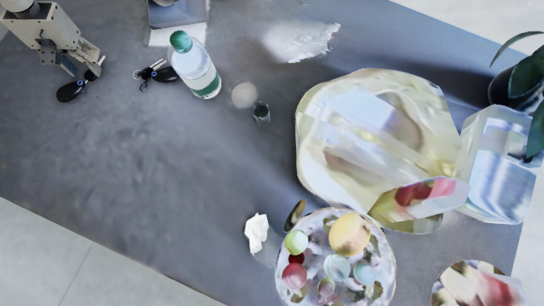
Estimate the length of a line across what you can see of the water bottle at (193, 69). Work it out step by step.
Physical size ≈ 6.4 cm
Edge pixels: (180, 76), (211, 60)
Apparent size = √((211 - 180)² + (76 - 60)²) = 35 px
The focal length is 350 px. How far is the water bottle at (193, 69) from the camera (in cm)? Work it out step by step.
Distance from the camera = focal length × physical size / apparent size = 350 × 6.4 / 35 = 64.0 cm
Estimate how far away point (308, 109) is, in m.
0.704
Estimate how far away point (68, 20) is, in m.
0.634
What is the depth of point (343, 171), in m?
0.670
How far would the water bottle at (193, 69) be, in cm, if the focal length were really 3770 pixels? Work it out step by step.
Distance from the camera = focal length × physical size / apparent size = 3770 × 6.4 / 35 = 689.4 cm
